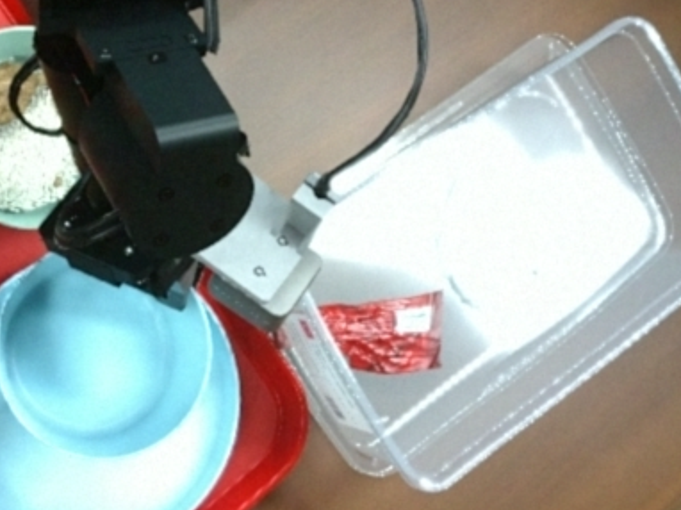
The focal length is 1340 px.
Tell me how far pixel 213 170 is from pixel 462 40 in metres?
0.473

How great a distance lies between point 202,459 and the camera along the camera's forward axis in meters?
0.858

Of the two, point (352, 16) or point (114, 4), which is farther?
point (352, 16)

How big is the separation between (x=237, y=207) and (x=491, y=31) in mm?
471

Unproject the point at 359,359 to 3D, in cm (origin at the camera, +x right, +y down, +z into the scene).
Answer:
(1.3, 7.0, 90.7)

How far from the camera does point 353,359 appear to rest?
906 mm

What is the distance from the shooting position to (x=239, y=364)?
0.881 m

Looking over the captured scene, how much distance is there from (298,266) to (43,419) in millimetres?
189

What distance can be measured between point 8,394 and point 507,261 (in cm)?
38.8

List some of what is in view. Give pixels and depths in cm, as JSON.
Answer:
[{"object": "red snack wrapper", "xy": [366, 341], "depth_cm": 90.7}, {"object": "clear plastic bin", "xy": [592, 170], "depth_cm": 100.4}]

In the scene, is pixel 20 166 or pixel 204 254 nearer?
pixel 204 254

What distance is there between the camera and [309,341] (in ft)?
2.723

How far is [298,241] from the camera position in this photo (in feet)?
2.130

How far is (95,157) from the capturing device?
0.556 m

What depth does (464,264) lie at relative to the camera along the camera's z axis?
932 millimetres

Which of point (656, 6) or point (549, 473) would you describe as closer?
point (549, 473)

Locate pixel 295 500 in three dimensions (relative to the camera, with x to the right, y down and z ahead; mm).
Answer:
(-30, 164, 896)

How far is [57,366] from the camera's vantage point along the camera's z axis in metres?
0.746
